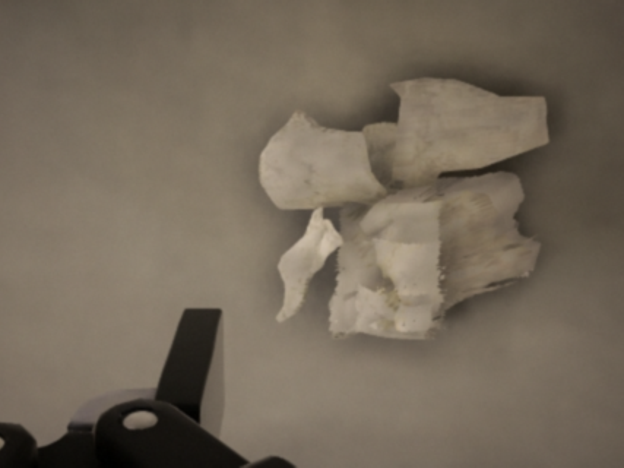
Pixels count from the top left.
> How much distance lies between pixel x=44, y=325 and the white scraps at x=472, y=239, point to point? Use inches. Round it. Return JSON.
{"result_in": 5}
> How far is pixel x=488, y=432 located from pixel x=431, y=274? Use inches. Round it. Return JSON.
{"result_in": 3}
> Guess how far pixel x=580, y=233 is from the lens. Use inches. Round it. Return JSON.
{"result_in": 9}
